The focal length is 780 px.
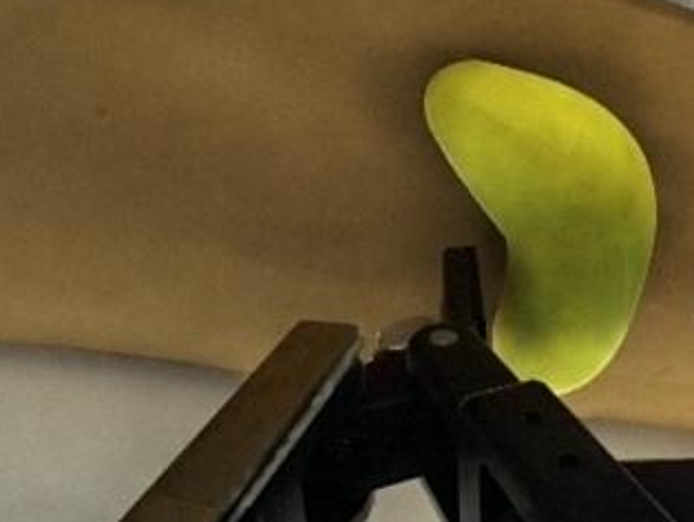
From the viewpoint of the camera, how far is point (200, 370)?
0.220m

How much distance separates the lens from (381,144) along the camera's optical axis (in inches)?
6.06

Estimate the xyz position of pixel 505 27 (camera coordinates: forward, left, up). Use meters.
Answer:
(0.135, -0.028, 0.041)

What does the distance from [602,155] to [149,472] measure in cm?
13.0

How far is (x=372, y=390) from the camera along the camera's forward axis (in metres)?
0.119

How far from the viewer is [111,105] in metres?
0.152

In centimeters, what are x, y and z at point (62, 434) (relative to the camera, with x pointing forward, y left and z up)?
(19.6, 6.6, -4.1)

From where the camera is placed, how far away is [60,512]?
0.181 metres

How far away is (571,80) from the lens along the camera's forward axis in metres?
0.142

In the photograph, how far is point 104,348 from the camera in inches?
8.38

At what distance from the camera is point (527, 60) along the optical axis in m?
0.140

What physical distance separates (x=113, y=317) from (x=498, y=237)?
0.097 meters

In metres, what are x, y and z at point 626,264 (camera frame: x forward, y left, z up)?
(0.138, -0.052, -0.001)

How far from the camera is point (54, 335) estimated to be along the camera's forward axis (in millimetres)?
208
